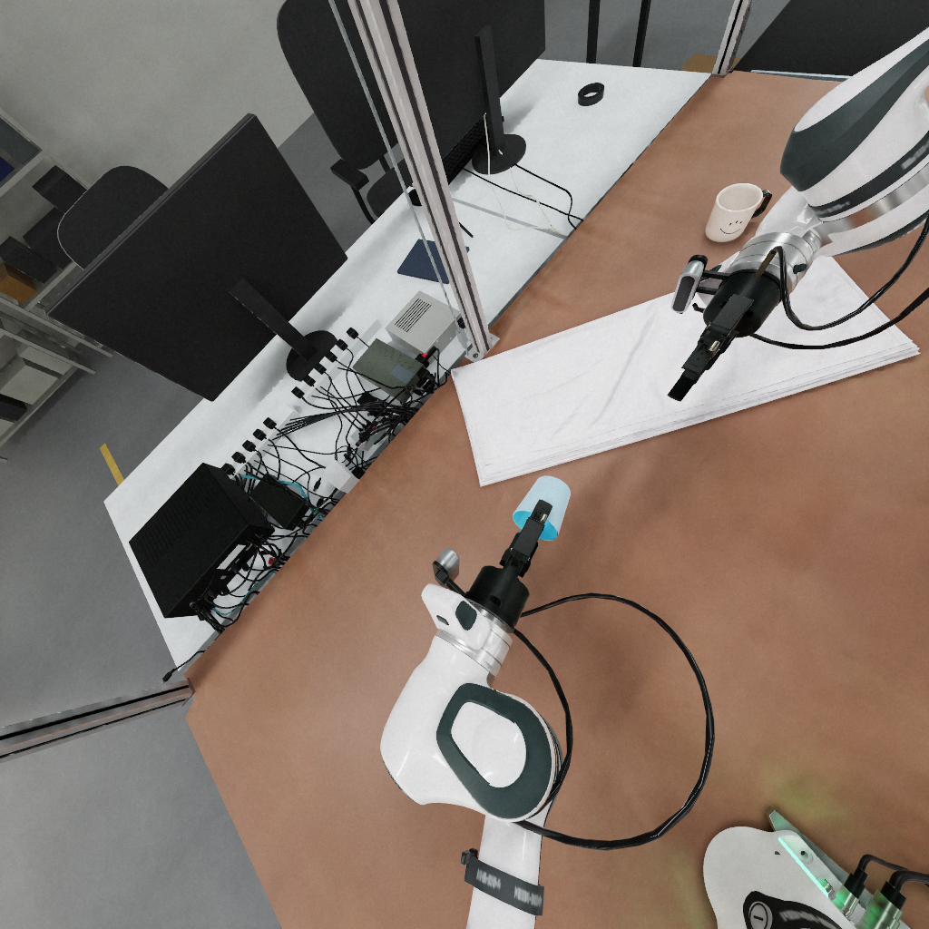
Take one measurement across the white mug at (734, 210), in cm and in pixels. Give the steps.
Real span ≈ 10.0 cm
Opposite edges: (718, 193), (747, 223)
Span in pixels = √((747 − 718)² + (223 − 193)²) = 42 px
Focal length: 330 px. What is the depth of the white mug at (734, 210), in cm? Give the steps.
Depth = focal length × real span / span in pixels = 330 × 10.0 / 42 = 78.6 cm
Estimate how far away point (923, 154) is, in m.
0.339
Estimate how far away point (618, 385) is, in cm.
78.4
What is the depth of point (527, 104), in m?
1.263
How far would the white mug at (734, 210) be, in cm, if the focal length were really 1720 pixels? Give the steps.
Depth = focal length × real span / span in pixels = 1720 × 10.0 / 42 = 409.5 cm
